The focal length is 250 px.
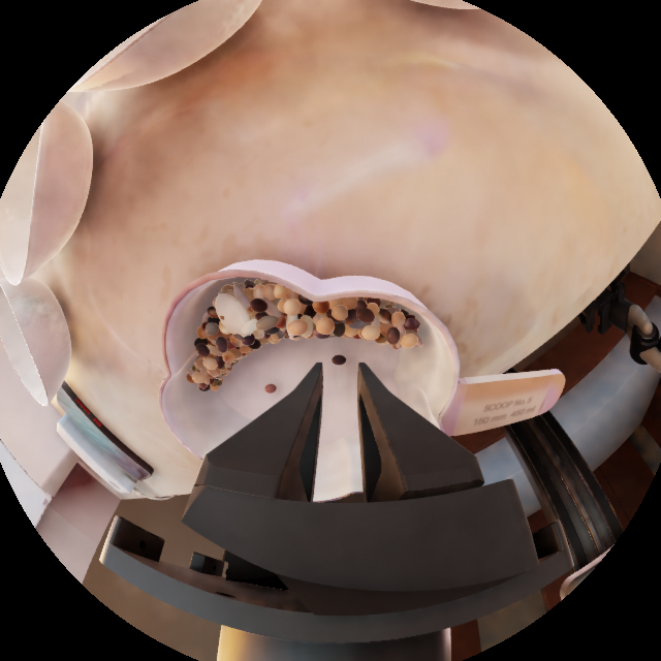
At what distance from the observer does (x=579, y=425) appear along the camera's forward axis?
0.583 m

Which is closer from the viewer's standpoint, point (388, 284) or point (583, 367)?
point (388, 284)

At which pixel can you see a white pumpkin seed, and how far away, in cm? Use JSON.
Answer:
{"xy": [227, 309], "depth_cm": 9.1}

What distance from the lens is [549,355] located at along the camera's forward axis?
915mm

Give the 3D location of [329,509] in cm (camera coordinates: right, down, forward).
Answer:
(0.0, 3.2, 3.6)

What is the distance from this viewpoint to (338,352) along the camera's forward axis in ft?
0.403

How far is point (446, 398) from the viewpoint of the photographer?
0.090m

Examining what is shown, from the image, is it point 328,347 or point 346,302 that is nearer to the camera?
point 346,302

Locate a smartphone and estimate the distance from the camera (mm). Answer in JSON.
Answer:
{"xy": [74, 409], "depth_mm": 166}

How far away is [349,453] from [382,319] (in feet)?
0.332

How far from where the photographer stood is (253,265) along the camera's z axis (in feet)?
0.266

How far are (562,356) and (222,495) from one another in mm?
1457

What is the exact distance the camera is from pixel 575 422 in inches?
23.83

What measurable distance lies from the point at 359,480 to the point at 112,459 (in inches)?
13.16

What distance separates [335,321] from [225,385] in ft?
0.284

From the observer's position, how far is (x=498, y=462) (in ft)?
2.521

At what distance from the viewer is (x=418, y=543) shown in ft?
0.097

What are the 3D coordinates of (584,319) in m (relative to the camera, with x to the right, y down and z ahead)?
(0.500, -0.021, 0.297)

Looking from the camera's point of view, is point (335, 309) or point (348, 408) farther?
point (348, 408)
